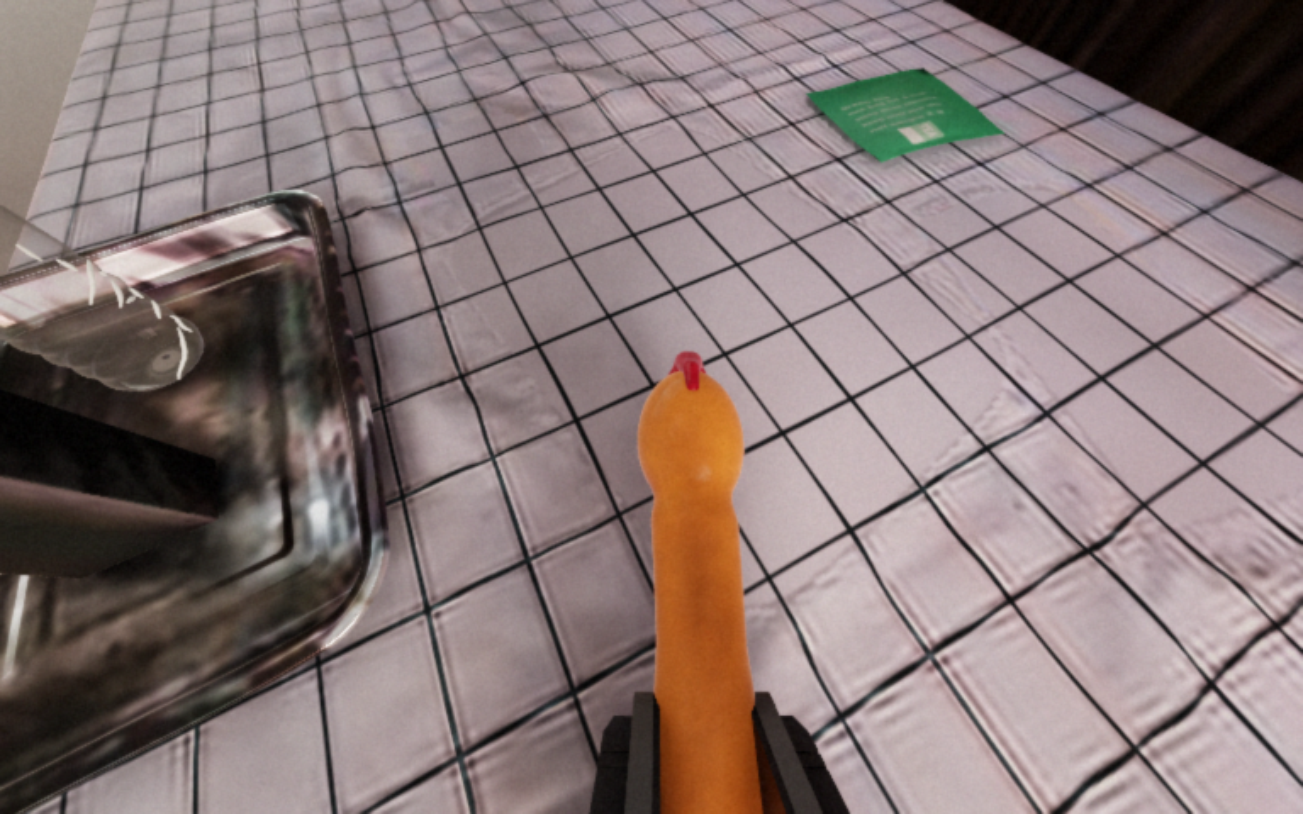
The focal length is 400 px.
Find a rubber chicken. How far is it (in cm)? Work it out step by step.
Location: (691, 479)
Edges: (655, 585), (742, 581)
Size in pixels = √((742 − 655)² + (585 − 581)²) = 87 px
Physical size ≈ 2.4 cm
Depth = focal length × physical size ÷ size in pixels = 400 × 2.4 ÷ 87 = 11.0 cm
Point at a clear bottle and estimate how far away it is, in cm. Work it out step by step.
Location: (63, 299)
Edges: (50, 362), (105, 273)
Size in pixels = √((105 − 50)² + (362 − 273)²) = 105 px
Physical size ≈ 4.2 cm
Depth = focal length × physical size ÷ size in pixels = 400 × 4.2 ÷ 105 = 16.0 cm
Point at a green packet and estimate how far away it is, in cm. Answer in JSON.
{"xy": [889, 124], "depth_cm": 27.3}
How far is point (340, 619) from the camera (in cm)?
13.0
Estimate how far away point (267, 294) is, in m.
0.220
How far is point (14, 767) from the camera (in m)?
0.130
